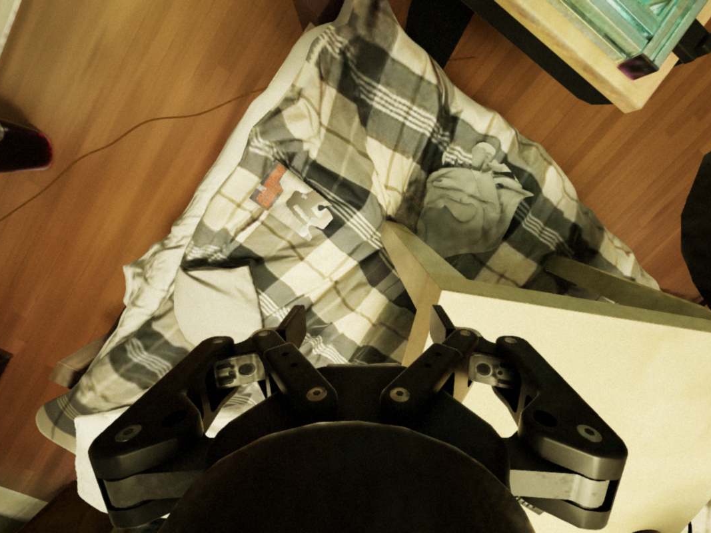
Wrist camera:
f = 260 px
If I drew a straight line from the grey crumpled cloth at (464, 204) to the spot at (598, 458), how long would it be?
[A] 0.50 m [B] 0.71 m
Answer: [A]
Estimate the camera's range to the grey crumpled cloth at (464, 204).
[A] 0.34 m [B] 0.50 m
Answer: [B]
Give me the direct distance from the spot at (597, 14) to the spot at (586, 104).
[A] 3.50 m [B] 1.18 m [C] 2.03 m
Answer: [B]
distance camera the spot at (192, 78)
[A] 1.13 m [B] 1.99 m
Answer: [A]
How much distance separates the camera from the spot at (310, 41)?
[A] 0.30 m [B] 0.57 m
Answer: [B]
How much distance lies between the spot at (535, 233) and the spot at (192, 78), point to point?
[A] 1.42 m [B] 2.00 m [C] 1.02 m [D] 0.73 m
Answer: [A]
